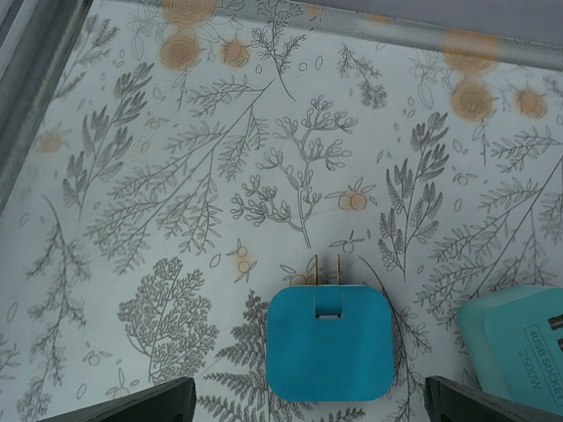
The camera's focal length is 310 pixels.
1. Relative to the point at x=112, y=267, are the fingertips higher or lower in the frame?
The fingertips are lower in the frame.
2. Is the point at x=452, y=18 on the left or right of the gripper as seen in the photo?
Right, as far as I can tell.
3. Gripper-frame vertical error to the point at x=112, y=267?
Go 3.6 centimeters up.
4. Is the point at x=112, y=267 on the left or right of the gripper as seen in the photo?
Left, as far as I can tell.
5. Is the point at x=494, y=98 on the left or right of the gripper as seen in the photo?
Right, as far as I can tell.
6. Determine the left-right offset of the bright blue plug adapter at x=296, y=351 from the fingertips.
0.9 centimeters left, approximately.
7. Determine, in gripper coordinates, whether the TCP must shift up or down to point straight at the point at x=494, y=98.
It's up in the gripper's frame.
